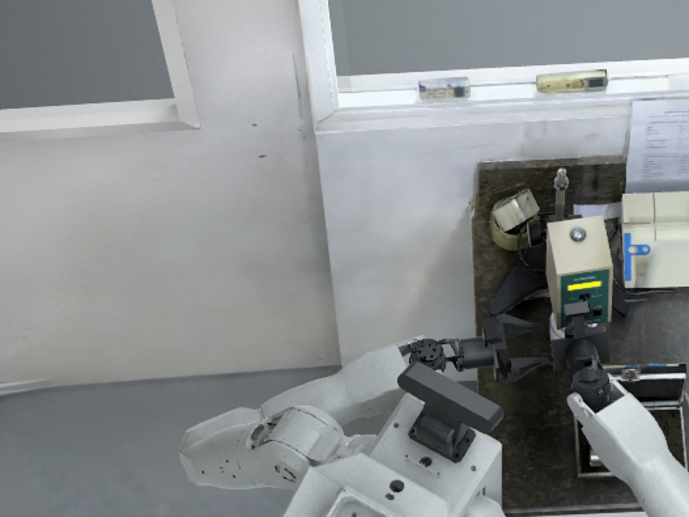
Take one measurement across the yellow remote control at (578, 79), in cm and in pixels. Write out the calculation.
True span ≈ 13.6 cm
Opposite edges: (536, 82), (609, 77)
Apparent span = sqrt((609 - 536)^2 + (82 - 77)^2) = 73 px
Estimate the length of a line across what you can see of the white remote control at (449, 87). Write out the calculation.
True span ≈ 9.4 cm
Opposite edges: (418, 90), (469, 86)
Apparent span = sqrt((469 - 418)^2 + (90 - 86)^2) = 51 px
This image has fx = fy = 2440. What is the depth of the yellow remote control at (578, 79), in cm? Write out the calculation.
Distance = focal length * true span / apparent span = 2440 * 13.6 / 73 = 454.6 cm
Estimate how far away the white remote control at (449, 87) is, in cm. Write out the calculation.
Distance = focal length * true span / apparent span = 2440 * 9.4 / 51 = 449.7 cm
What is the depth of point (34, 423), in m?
5.655
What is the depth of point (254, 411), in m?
4.480
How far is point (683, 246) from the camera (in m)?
4.720
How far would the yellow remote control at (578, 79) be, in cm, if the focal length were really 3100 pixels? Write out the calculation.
Distance = focal length * true span / apparent span = 3100 * 13.6 / 73 = 577.5 cm
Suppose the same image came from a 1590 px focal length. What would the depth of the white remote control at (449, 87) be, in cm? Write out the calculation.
Distance = focal length * true span / apparent span = 1590 * 9.4 / 51 = 293.1 cm
